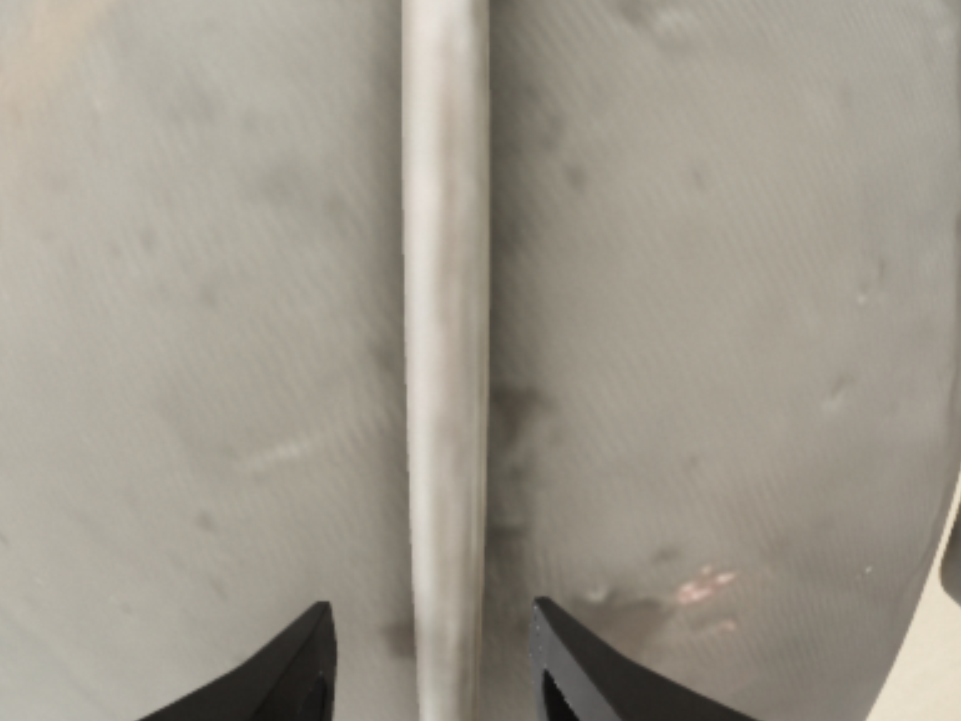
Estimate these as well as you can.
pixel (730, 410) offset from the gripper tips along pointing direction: 1.4 cm
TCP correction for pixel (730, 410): 6.3 cm to the right / 3.9 cm up
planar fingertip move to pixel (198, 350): 4.5 cm to the left / 5.3 cm up
